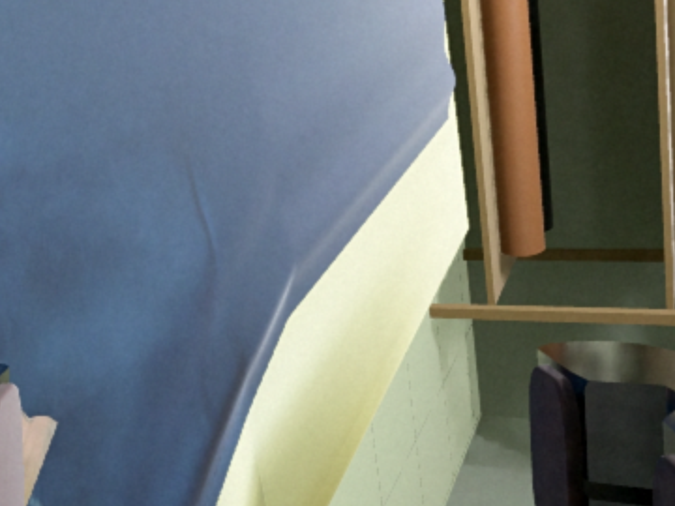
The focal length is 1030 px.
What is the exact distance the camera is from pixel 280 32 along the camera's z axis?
1.859 feet

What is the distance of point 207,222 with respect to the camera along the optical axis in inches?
18.82

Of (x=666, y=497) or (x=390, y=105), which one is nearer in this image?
(x=666, y=497)

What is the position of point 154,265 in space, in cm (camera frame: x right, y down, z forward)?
(-7.9, 0.5, 43.7)

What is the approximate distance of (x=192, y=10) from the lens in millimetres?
468

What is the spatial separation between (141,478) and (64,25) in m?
0.188

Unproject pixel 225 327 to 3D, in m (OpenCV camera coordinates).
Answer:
(-0.055, 0.036, 0.498)

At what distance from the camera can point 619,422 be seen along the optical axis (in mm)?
157

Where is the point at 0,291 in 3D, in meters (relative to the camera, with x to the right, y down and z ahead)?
(-0.114, 0.013, 0.340)

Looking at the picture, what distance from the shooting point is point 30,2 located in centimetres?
35.3

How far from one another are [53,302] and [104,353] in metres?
0.040

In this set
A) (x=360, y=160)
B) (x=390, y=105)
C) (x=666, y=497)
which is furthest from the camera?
(x=390, y=105)

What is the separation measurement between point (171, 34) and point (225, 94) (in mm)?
59

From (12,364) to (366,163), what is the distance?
0.377 m

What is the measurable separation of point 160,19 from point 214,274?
4.79 inches

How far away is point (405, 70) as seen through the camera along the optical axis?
0.792 metres

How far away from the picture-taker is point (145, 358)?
42.9cm

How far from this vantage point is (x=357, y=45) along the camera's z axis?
68.4 centimetres

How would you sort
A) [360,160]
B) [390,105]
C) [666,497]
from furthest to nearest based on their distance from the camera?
1. [390,105]
2. [360,160]
3. [666,497]

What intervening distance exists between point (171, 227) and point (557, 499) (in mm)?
305

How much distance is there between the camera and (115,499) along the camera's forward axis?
40.9 cm
